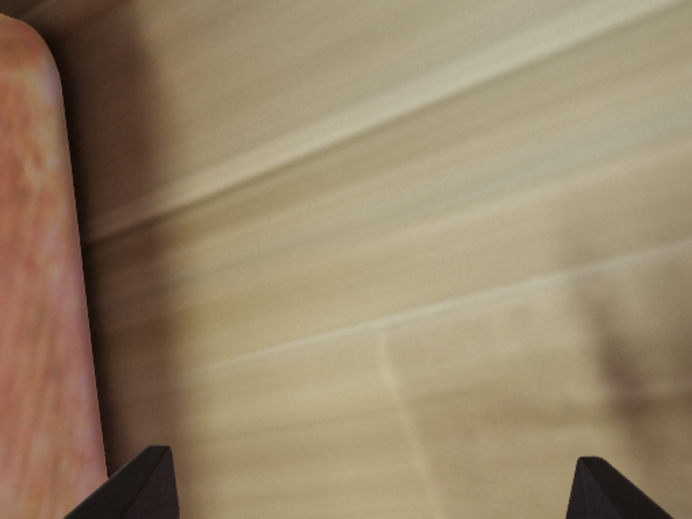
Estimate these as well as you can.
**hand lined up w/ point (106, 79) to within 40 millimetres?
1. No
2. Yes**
1. No

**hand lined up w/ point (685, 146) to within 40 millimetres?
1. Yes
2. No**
2. No

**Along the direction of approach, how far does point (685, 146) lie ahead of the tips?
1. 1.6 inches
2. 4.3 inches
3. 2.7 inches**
2. 4.3 inches

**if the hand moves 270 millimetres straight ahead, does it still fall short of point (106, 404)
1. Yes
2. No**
2. No

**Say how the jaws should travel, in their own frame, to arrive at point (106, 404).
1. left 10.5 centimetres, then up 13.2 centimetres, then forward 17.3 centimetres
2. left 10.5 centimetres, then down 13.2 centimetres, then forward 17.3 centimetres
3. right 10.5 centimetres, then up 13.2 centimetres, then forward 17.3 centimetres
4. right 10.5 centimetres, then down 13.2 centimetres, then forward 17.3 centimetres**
2. left 10.5 centimetres, then down 13.2 centimetres, then forward 17.3 centimetres

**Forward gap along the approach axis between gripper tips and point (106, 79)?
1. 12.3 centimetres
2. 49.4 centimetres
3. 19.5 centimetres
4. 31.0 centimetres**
3. 19.5 centimetres

